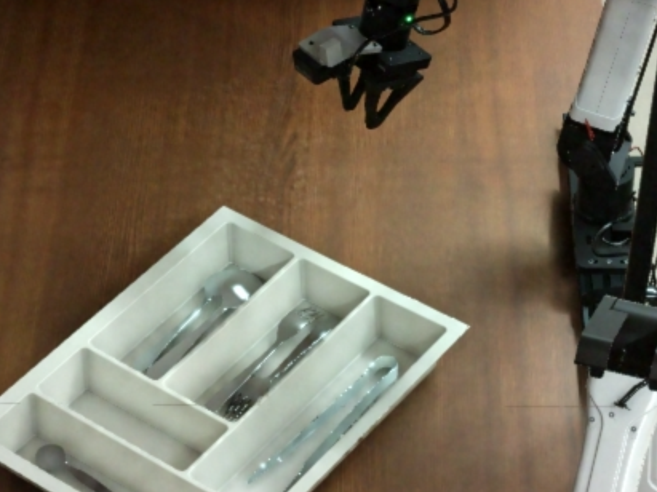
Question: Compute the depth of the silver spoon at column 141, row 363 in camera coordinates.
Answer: 2.47 m.

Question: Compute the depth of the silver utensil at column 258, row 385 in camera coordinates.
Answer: 2.42 m.

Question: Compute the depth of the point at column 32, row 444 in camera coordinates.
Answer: 2.39 m.

